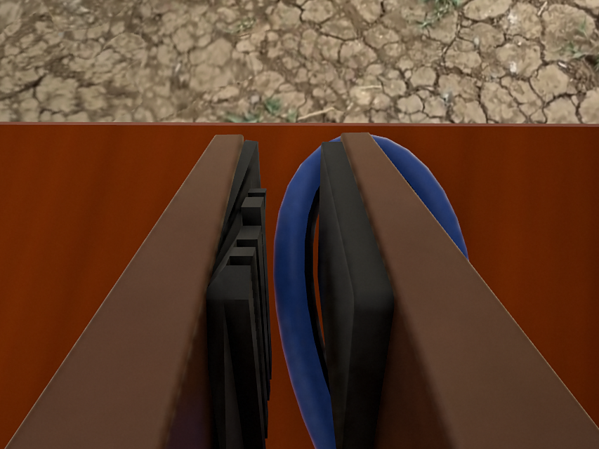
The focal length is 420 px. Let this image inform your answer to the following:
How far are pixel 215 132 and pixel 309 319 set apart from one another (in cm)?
4.7

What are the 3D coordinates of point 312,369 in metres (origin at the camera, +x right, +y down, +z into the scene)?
(0.002, 0.023, 0.066)

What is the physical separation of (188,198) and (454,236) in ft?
0.152

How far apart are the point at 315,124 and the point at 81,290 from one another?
2.38 inches

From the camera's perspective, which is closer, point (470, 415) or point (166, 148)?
point (470, 415)

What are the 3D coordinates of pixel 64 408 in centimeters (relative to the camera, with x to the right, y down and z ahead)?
(-1.3, 1.0, 2.3)

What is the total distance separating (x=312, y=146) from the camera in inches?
3.61

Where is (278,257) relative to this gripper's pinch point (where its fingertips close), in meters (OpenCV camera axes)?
(-0.002, 0.007, 0.002)

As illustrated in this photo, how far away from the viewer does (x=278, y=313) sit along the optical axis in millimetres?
70

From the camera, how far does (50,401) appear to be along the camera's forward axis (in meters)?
0.023

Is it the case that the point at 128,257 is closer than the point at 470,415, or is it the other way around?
the point at 470,415

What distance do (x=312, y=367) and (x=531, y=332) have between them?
0.047 m

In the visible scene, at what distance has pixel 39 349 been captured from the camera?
0.267 ft

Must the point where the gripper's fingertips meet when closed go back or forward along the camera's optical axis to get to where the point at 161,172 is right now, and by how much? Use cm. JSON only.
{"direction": "forward", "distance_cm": 2.1}

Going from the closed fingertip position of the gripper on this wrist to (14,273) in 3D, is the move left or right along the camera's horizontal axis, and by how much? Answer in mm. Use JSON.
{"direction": "left", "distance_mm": 57}

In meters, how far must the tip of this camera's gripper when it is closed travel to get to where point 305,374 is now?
0.025

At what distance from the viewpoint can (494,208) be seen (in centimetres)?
8.9

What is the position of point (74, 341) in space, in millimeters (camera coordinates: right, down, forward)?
(-44, 23, 82)

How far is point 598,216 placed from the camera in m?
0.089

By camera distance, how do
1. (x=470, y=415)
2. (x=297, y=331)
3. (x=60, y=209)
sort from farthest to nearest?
1. (x=60, y=209)
2. (x=297, y=331)
3. (x=470, y=415)

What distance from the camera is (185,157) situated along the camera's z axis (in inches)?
3.57

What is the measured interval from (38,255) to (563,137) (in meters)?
0.114

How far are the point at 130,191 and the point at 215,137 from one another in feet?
0.121

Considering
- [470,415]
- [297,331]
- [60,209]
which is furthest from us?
[60,209]

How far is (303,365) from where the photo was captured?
0.066m

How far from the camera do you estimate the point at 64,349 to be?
0.081m

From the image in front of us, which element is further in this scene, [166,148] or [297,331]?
[166,148]
